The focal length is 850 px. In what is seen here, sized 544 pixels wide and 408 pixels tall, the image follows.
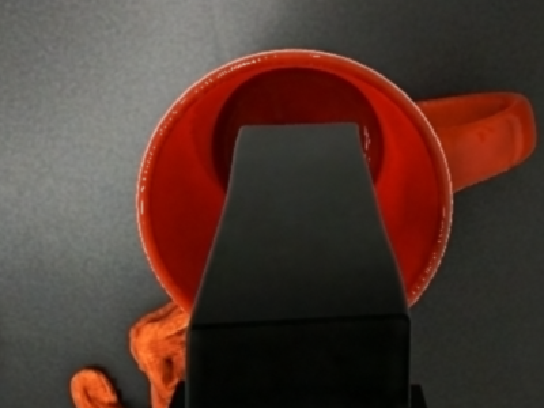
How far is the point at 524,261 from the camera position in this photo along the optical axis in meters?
0.359

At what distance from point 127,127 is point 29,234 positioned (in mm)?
64

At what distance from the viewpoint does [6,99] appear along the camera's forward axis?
0.351 m

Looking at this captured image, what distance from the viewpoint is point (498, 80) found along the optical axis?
341 mm

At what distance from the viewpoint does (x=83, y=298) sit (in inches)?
14.59

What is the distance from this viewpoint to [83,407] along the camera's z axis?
37.2 cm

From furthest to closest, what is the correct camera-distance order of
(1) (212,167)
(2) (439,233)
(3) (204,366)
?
(1) (212,167) → (2) (439,233) → (3) (204,366)

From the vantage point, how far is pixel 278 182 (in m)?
0.154

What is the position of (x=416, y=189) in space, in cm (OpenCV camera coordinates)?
(4.6, -0.5, 26.8)

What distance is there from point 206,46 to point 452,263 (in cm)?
13.7

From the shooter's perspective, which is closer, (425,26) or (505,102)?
(505,102)

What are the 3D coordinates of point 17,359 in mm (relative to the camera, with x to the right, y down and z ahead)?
(-113, 69, 379)

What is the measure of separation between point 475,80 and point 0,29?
0.190m

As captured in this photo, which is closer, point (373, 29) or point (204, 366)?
point (204, 366)

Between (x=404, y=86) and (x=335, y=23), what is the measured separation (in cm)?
3.7

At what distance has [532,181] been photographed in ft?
1.150

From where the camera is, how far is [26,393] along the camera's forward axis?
0.383m

